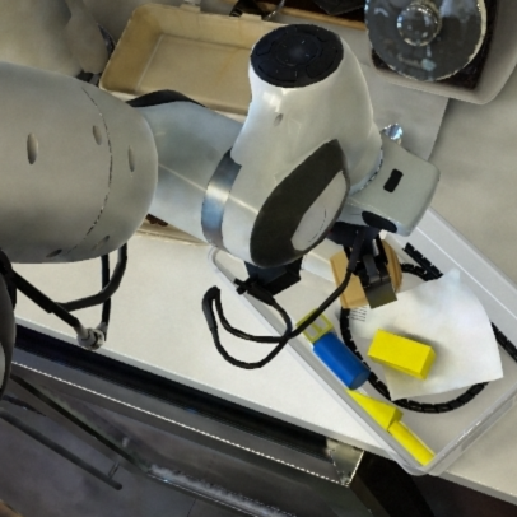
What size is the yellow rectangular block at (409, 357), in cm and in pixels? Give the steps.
True size ≈ 6.5 cm
Edge pixels: (372, 343), (431, 365)
Size in the image = √((431 - 372)² + (365 - 343)²) = 63 px
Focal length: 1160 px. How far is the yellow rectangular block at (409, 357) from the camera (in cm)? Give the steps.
Distance from the camera = focal length × true size / size in the image = 1160 × 6.5 / 63 = 119.7 cm
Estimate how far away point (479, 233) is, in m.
1.247
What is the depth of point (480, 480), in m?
1.145
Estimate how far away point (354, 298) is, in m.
1.137
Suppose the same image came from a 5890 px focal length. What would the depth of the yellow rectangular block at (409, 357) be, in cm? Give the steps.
Distance from the camera = focal length × true size / size in the image = 5890 × 6.5 / 63 = 607.7 cm
